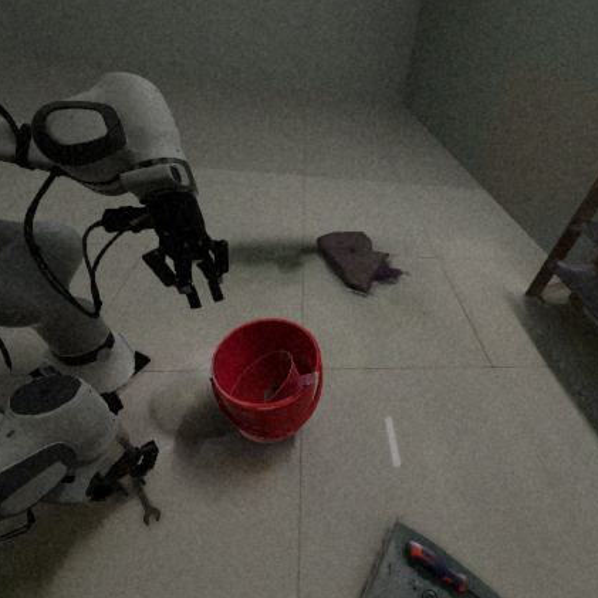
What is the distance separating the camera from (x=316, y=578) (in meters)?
0.602

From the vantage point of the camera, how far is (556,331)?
1.024 metres

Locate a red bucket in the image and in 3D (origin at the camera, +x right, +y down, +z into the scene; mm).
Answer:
(300, 341), at (31, 110, 813)

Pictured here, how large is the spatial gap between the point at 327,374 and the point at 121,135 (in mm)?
700

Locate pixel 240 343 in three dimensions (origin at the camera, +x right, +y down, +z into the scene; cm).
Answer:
(-11.0, 11.1, 82.3)

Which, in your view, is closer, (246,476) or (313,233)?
(246,476)

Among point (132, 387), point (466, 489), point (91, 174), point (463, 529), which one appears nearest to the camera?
point (91, 174)

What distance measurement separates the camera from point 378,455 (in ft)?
2.483

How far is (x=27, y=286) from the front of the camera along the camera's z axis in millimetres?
654

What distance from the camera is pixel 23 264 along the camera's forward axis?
26.41 inches

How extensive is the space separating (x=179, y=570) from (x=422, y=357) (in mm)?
762

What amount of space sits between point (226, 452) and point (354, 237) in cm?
100.8

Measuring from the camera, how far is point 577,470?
68.4 cm

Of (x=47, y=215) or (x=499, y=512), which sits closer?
(x=499, y=512)

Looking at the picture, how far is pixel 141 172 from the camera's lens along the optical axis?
1.615ft

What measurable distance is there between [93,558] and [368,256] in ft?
3.767

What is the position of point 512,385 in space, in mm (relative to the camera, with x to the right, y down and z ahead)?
(670, 269, 873)

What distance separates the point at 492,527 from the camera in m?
0.623
